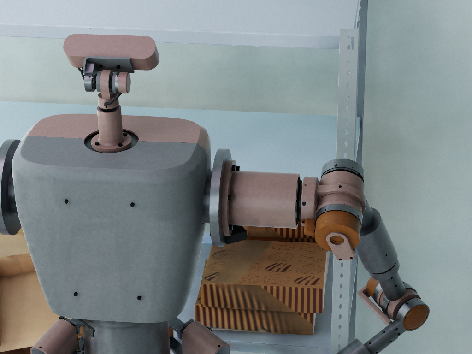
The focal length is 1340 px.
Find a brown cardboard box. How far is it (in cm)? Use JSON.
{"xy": [301, 289], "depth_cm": 285.5}
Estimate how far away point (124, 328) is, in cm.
234.7
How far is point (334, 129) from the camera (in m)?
2.988
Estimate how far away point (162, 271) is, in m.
2.246
